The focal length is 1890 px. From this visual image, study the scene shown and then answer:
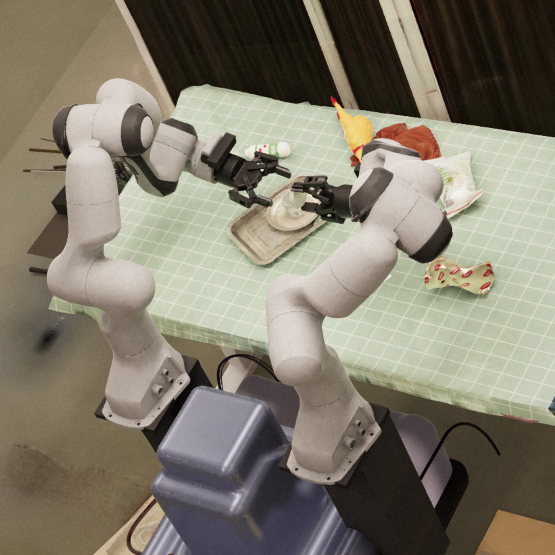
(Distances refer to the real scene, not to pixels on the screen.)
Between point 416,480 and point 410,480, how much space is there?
1.14 inches

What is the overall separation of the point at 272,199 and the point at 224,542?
853 millimetres

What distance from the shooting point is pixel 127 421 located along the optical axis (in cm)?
420.6

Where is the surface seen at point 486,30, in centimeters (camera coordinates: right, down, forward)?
(50.9, -60.4, 460.8)

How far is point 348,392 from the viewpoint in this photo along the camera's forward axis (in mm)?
3901

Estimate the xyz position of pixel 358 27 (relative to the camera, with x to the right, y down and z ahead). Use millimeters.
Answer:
(208, -641, 4834)

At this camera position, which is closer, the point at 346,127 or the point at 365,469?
the point at 365,469

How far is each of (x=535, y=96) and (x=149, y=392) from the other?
1334 millimetres

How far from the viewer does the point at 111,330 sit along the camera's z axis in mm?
4079

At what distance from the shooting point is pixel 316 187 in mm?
4188

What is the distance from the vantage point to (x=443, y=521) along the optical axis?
4464 millimetres

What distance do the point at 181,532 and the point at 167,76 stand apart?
1.49 m

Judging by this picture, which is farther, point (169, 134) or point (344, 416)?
point (169, 134)

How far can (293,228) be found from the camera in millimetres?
4437

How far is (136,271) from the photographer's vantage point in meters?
3.97

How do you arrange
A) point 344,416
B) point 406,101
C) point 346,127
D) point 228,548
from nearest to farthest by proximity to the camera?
point 344,416, point 228,548, point 346,127, point 406,101

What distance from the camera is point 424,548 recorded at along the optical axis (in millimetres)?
4308
